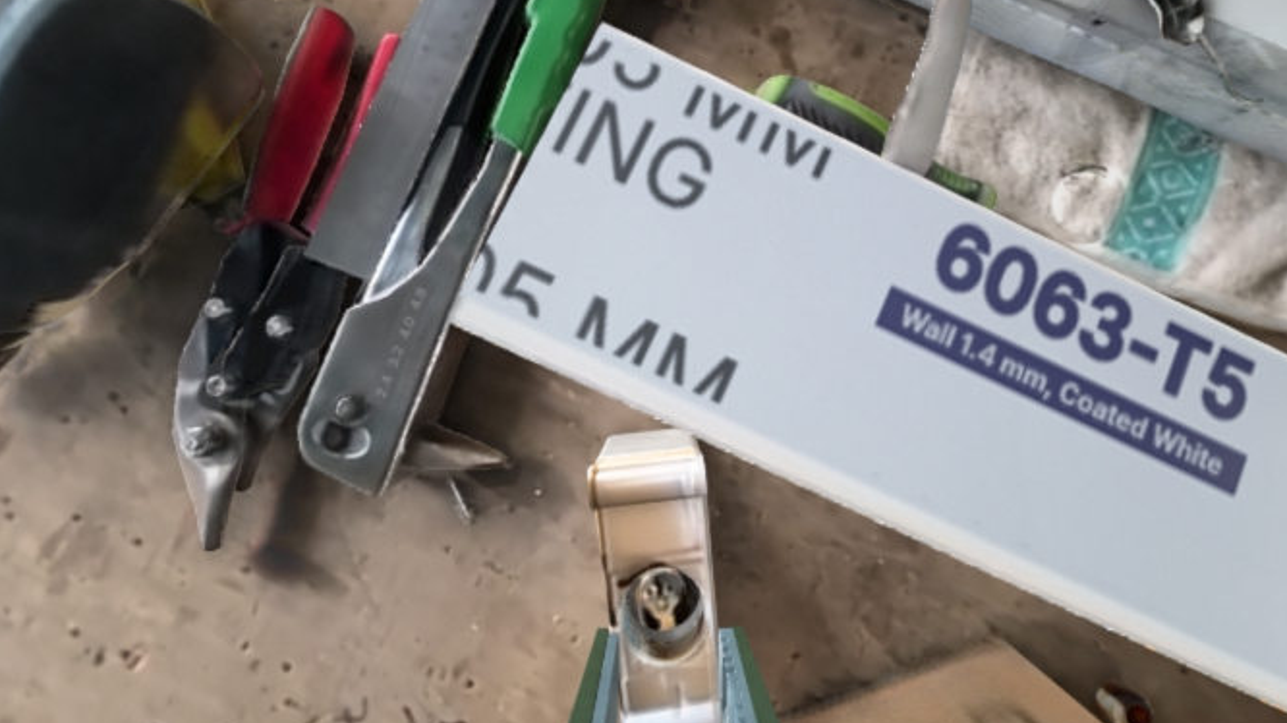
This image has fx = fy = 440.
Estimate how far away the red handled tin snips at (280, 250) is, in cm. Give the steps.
Actual size ≈ 23.5 cm
Edges: (205, 550), (340, 15)
Size in pixels = √((340 - 205)² + (550 - 15)²) = 552 px
Distance = focal length · actual size / size in pixels = 440 · 23.5 / 552 = 18.7 cm
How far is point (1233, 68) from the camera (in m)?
0.179
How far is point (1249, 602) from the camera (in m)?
0.068
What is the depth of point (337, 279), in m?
0.198
